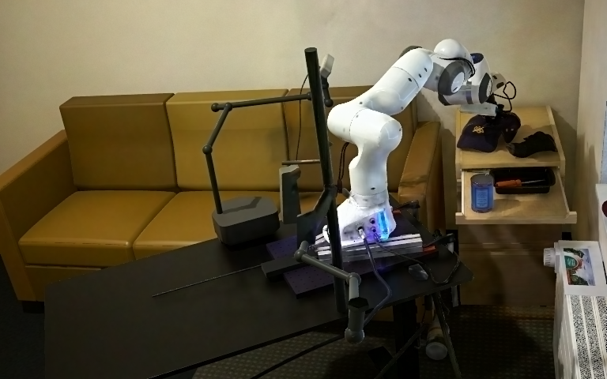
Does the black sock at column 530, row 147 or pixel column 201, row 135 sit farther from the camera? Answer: pixel column 201, row 135
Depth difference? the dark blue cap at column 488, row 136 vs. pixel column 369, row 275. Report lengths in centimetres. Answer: 66cm
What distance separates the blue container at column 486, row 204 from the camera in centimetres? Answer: 238cm
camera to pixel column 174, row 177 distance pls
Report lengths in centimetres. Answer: 345cm
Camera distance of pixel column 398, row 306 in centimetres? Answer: 233cm
